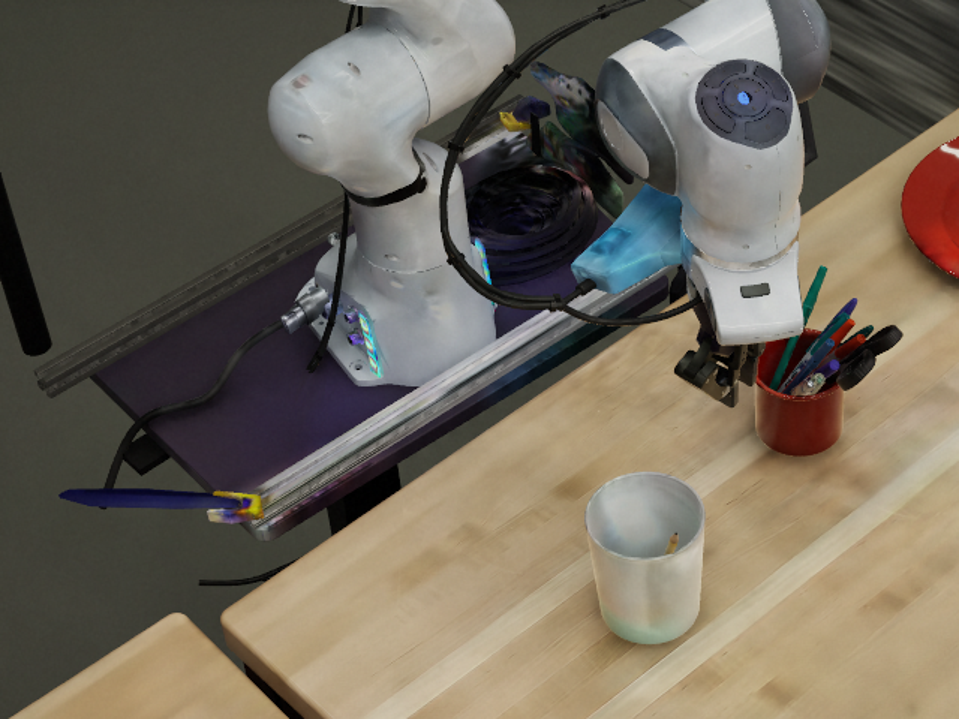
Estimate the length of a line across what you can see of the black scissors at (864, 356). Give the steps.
Physical span ≈ 6.9 cm
Opposite edges: (837, 384), (895, 325)
Span in the image = √((895 - 837)² + (384 - 325)²) = 83 px
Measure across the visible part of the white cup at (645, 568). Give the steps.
Physical span ≈ 14.4 cm
Opposite edges: (645, 472), (645, 643)
Span in the image = 643 - 472 = 171 px
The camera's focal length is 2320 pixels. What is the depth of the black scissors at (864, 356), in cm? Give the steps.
Depth = focal length × physical span / span in the image = 2320 × 6.9 / 83 = 192.9 cm
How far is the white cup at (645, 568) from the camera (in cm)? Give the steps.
Depth = focal length × physical span / span in the image = 2320 × 14.4 / 171 = 195.4 cm
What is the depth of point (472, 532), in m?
2.056
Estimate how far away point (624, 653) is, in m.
1.941
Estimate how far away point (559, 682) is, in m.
1.925
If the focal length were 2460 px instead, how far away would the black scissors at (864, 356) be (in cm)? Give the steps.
Depth = focal length × physical span / span in the image = 2460 × 6.9 / 83 = 204.5 cm
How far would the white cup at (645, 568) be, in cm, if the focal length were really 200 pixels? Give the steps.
Depth = focal length × physical span / span in the image = 200 × 14.4 / 171 = 16.8 cm
